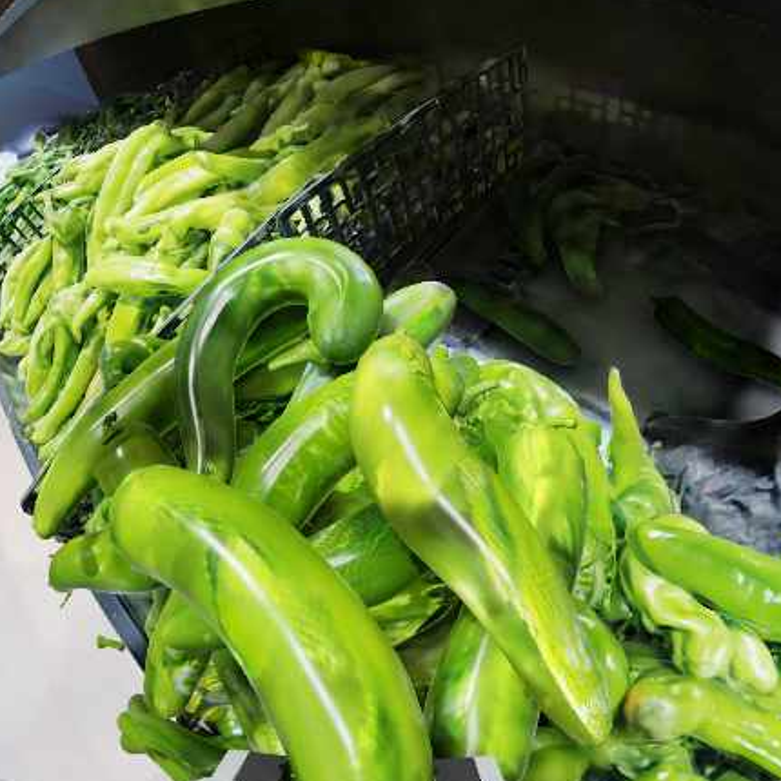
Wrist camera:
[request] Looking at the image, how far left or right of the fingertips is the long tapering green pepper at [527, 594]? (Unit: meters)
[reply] right by 0.046m
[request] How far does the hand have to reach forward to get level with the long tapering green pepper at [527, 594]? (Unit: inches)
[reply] 1.3in
